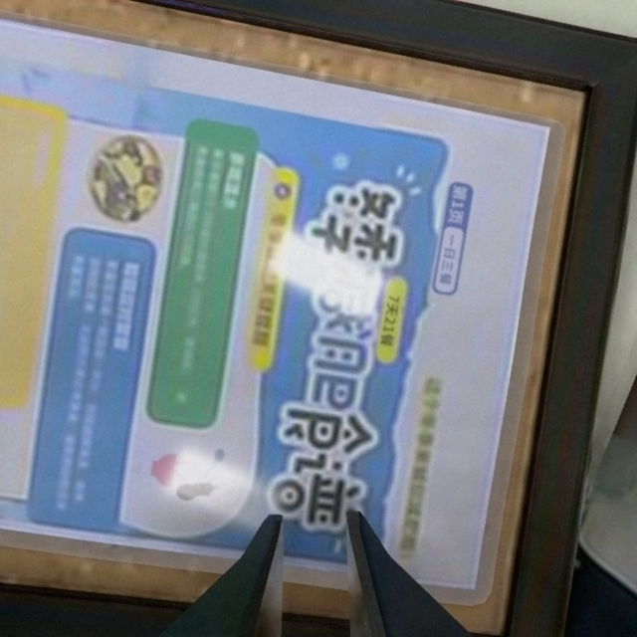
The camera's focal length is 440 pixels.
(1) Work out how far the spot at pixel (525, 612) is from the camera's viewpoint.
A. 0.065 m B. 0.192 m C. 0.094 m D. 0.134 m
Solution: B.
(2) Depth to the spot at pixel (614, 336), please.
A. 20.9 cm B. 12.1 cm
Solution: A.
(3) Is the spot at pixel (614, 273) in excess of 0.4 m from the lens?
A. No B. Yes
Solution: A.
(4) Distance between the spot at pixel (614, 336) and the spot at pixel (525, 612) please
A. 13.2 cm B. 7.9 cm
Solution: A.
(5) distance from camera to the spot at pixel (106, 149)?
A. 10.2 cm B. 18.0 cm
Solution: B.
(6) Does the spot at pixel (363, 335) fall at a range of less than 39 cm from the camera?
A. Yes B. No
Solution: A.
